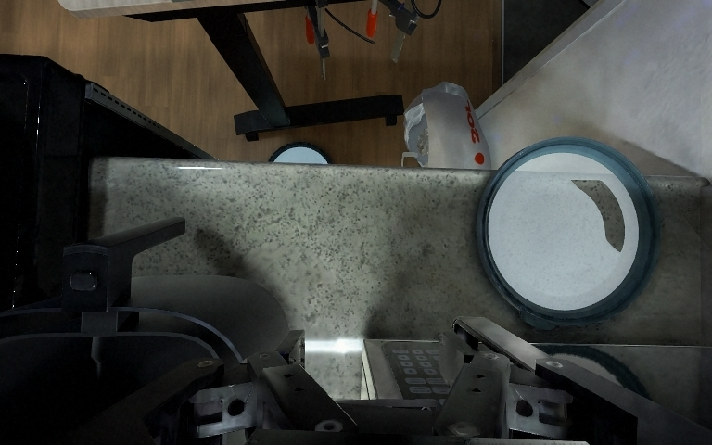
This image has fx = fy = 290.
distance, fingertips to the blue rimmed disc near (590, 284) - 416 millimetres
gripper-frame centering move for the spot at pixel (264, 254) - left 129 millimetres / up 42 millimetres
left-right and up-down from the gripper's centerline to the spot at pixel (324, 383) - left 50 millimetres / down 129 millimetres
